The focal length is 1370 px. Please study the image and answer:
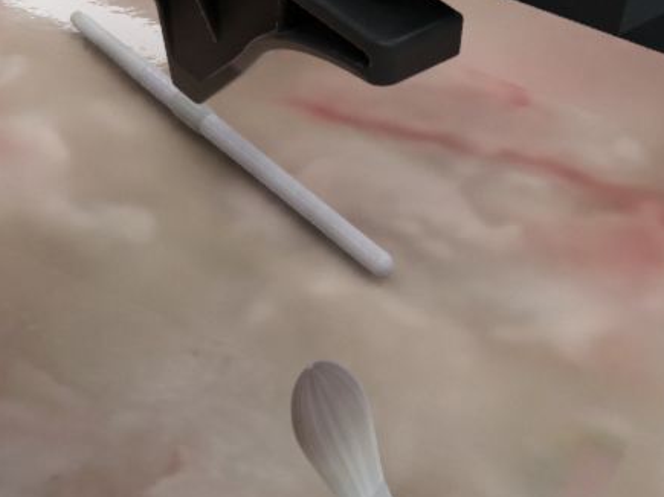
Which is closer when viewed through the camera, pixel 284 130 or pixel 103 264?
pixel 103 264

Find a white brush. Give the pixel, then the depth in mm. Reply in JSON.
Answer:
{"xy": [263, 168], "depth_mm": 388}

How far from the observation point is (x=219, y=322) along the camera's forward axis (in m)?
0.349

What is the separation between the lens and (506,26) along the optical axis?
464 mm

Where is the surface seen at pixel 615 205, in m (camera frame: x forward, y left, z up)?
(0.397, -0.081, 0.012)

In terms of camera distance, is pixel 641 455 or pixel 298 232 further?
pixel 298 232

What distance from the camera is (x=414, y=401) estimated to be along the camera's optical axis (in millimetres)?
334

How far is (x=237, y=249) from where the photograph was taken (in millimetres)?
371

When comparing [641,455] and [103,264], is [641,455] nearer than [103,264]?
Yes

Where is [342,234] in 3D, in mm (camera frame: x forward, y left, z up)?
(370, -3, 4)

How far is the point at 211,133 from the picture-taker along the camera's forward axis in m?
0.400

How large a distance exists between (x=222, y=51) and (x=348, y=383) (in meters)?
0.189

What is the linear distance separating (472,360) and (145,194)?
4.14 inches

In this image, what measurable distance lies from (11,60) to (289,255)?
0.408 feet

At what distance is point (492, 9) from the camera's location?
472 mm

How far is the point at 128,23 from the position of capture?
1.478 ft

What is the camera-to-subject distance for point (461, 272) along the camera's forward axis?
0.371m

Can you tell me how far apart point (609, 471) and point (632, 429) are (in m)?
0.015
